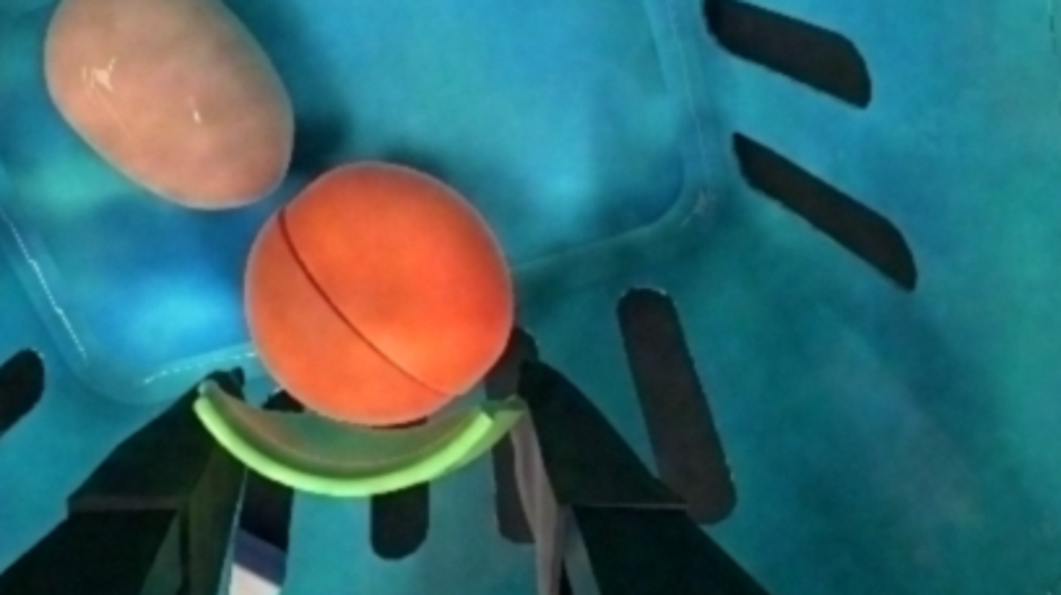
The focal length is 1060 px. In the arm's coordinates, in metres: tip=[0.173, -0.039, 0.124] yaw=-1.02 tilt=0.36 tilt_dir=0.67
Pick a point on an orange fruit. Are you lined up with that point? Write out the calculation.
Orange fruit: at (354, 367)
Spot straight below the gripper: (430, 91)
Error right in the picture ≈ -0.013 m
Error up in the picture ≈ -0.041 m
Picture right, in the arm's axes = (cos(yaw), sin(yaw)) = (cos(-1.02), sin(-1.02)) = (0.523, -0.852)
Picture up, in the arm's axes = (-sin(yaw), cos(yaw)) = (0.852, 0.523)
Move = error right × picture right + error up × picture up = -0.013 × (0.523, -0.852) + (-0.041) × (0.852, 0.523) = (-0.042, -0.010) m
Goal = tip + move = (0.173, -0.039) + (-0.042, -0.010) = (0.131, -0.049) m
Distance to move = √((-0.042)² + (-0.010)²) = 0.043 m
Lined up (within 0.02 m)? 0.043 ≥ 0.02, so no
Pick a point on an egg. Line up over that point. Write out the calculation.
Egg: at (172, 94)
Spot straight below the gripper: (430, 91)
Error right in the picture ≈ -0.050 m
Error up in the picture ≈ 0.011 m
Picture right, in the arm's axes = (cos(yaw), sin(yaw)) = (cos(-1.02), sin(-1.02)) = (0.523, -0.852)
Picture up, in the arm's axes = (-sin(yaw), cos(yaw)) = (0.852, 0.523)
Move = error right × picture right + error up × picture up = -0.050 × (0.523, -0.852) + 0.011 × (0.852, 0.523) = (-0.017, 0.048) m
Goal = tip + move = (0.173, -0.039) + (-0.017, 0.048) = (0.156, 0.009) m
Distance to move = √((-0.017)² + 0.048²) = 0.051 m
Lined up before the move (within 0.02 m)? 0.051 ≥ 0.02, so no
